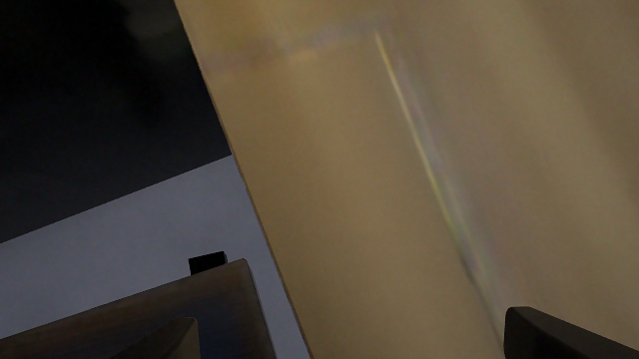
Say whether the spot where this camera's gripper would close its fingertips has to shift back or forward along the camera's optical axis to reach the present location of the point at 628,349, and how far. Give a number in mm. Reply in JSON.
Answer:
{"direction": "back", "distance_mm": 26}

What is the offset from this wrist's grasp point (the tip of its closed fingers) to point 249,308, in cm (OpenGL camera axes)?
(-2.8, -0.8, -5.8)

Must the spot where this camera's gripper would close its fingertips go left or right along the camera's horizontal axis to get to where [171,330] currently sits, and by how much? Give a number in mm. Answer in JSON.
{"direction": "left", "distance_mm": 33}

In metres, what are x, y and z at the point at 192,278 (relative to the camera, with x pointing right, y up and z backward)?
(-0.039, -0.030, -0.168)

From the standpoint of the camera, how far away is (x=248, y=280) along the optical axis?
0.555 feet

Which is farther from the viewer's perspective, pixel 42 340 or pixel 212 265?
pixel 212 265

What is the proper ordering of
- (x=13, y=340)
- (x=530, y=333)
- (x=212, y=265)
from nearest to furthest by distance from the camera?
1. (x=530, y=333)
2. (x=13, y=340)
3. (x=212, y=265)

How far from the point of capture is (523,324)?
0.10 metres

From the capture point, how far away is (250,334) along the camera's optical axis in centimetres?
16.5

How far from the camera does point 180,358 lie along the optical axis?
9.2cm

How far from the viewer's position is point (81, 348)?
161 millimetres

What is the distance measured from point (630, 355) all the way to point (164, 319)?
125 mm

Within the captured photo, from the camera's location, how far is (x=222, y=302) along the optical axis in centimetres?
16.7

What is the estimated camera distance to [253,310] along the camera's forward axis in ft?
0.55

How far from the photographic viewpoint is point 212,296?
0.17 metres

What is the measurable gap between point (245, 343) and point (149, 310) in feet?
0.10

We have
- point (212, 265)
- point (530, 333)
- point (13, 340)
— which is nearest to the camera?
point (530, 333)

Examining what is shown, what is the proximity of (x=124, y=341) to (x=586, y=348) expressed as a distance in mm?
127

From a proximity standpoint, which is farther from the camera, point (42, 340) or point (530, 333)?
point (42, 340)

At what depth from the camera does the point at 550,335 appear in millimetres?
90

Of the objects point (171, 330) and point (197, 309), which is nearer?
point (171, 330)

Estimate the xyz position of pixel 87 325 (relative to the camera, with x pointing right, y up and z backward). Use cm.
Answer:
(-6.8, -4.3, -16.3)

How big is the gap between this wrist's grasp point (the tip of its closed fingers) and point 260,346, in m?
0.06

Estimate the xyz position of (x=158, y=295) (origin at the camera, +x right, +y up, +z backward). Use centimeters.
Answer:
(-4.9, -3.5, -16.7)
